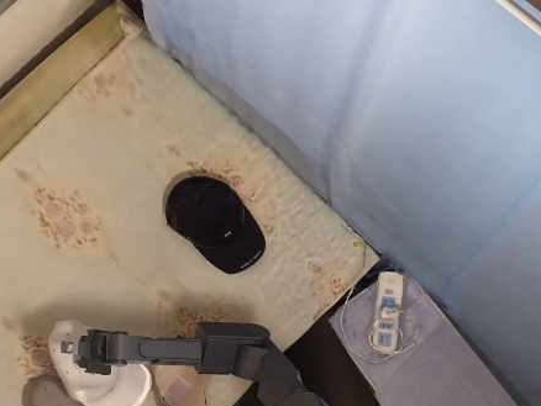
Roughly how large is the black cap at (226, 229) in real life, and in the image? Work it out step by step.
Actual size ≈ 28.1 cm
Endpoints: (175, 185), (259, 259)
Size in pixels = √((259 − 175)² + (259 − 185)²) = 112 px
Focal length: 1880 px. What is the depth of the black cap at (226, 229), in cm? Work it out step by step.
Depth = focal length × actual size ÷ size in pixels = 1880 × 28.1 ÷ 112 = 471.7 cm
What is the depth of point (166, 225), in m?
4.759
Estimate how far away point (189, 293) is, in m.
4.729
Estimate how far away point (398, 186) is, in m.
4.152
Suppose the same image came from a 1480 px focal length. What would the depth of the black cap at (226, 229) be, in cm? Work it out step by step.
Depth = focal length × actual size ÷ size in pixels = 1480 × 28.1 ÷ 112 = 371.3 cm
